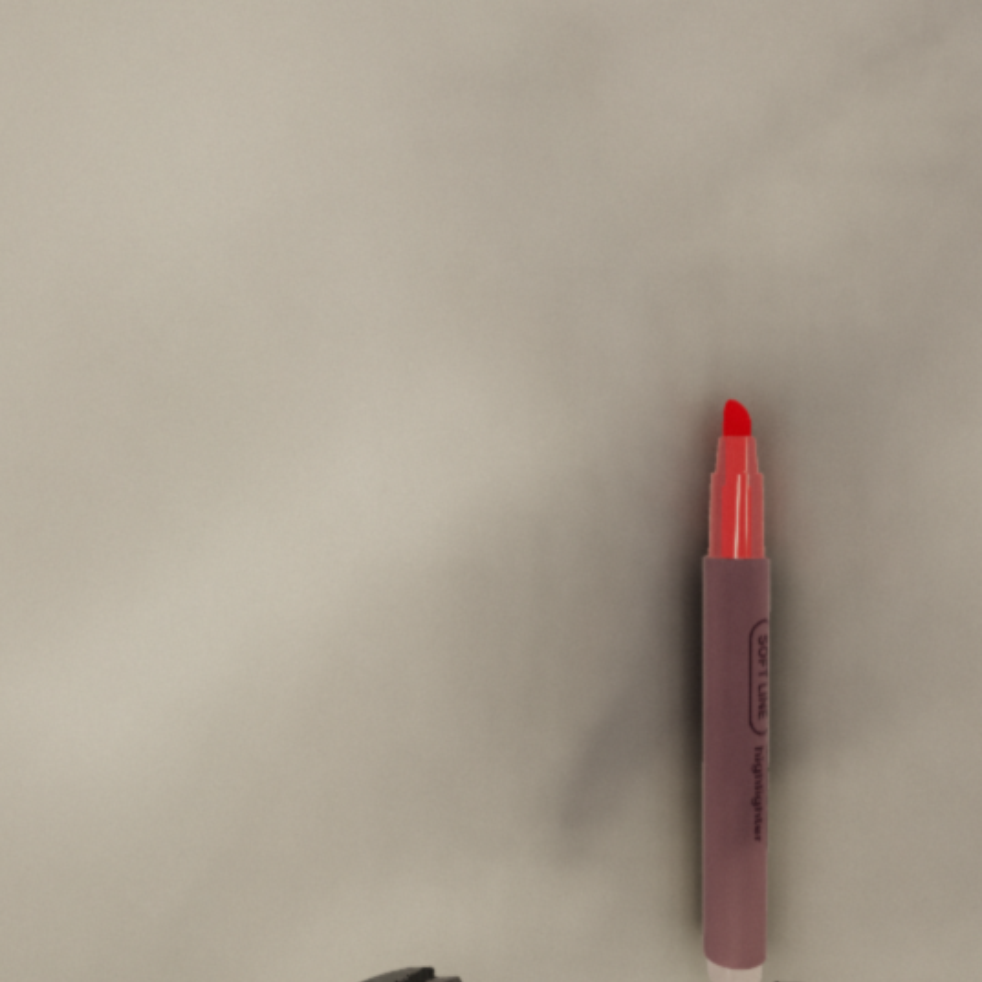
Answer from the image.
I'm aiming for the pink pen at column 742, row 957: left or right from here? Right.
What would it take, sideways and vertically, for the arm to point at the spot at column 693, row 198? 1.9cm to the right, 9.0cm up.
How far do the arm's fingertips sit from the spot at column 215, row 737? Around 8.4cm.
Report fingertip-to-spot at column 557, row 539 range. Around 7.2cm.
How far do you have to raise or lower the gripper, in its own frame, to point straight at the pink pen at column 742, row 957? 3.2cm down.
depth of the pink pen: Around 14.9cm.
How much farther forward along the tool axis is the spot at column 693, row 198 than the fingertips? Around 8.8cm.
